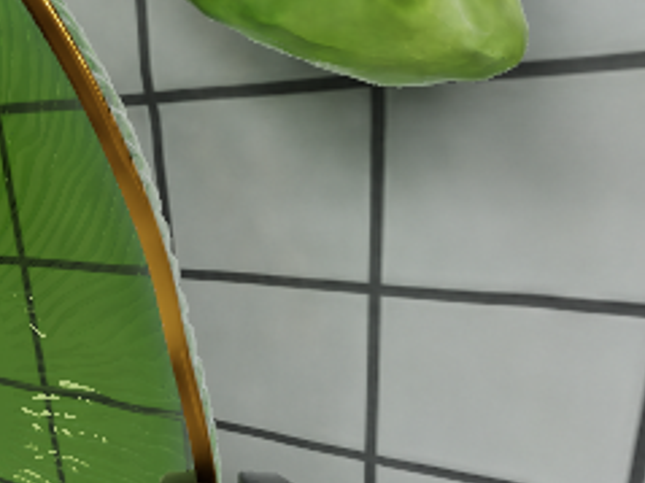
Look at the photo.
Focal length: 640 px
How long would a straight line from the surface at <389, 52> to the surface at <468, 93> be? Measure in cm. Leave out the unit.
3.6

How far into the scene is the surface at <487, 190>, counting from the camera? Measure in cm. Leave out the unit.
12.3

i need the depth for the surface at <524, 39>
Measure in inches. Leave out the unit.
3.2

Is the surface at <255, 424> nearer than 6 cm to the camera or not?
no

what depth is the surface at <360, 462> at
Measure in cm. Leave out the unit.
14.4

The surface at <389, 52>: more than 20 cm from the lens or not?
no

